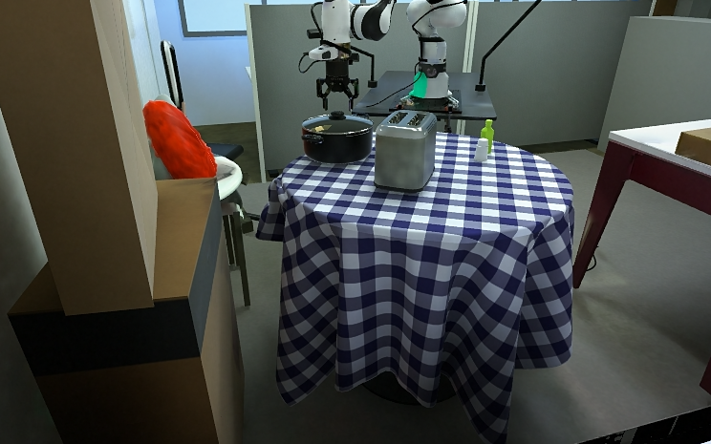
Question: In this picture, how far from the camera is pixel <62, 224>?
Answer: around 0.75 m

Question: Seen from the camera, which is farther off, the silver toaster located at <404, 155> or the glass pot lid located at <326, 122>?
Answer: the glass pot lid

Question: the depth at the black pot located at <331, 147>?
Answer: around 1.49 m

